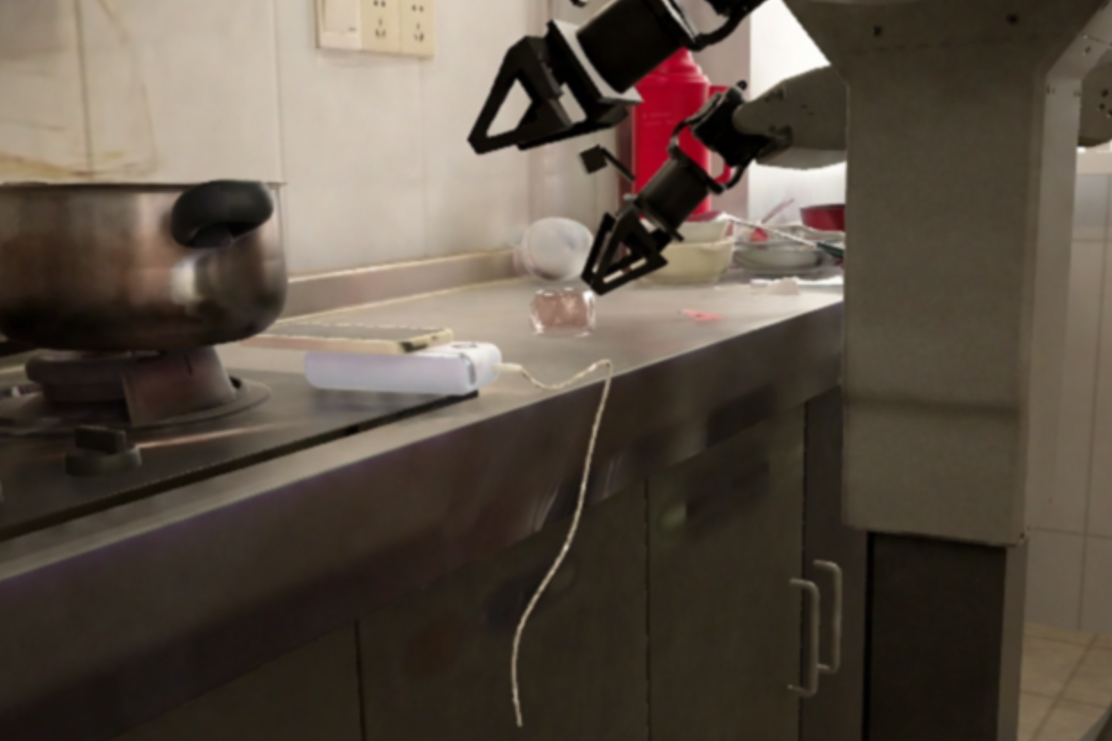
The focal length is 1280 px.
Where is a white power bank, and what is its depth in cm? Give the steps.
Pixel: (441, 364)
Edges: (304, 368), (521, 368)
Size in pixels = 521 - 304 = 217 px
Actual size ≈ 17.6 cm
Distance from the camera = focal length × actual size / size in pixels = 1280 × 17.6 / 217 = 103.8 cm
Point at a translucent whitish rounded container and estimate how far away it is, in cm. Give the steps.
Pixel: (543, 238)
Edges: (556, 218), (556, 280)
Size in pixels = 280 - 218 = 62 px
Actual size ≈ 9.4 cm
Distance from the camera = focal length × actual size / size in pixels = 1280 × 9.4 / 62 = 194.1 cm
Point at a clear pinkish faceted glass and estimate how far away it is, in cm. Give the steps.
Pixel: (561, 319)
Edges: (530, 313), (594, 313)
Size in pixels = 594 - 530 = 64 px
Actual size ≈ 6.8 cm
Distance from the camera = focal length × actual size / size in pixels = 1280 × 6.8 / 64 = 136.0 cm
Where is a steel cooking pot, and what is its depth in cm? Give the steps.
Pixel: (58, 289)
Edges: (126, 182), (127, 350)
Size in pixels = √((127 - 126)² + (350 - 182)²) = 168 px
Actual size ≈ 11.3 cm
Distance from the camera = focal length × actual size / size in pixels = 1280 × 11.3 / 168 = 86.1 cm
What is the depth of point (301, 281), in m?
1.626
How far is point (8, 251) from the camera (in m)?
0.863
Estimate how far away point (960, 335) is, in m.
1.069
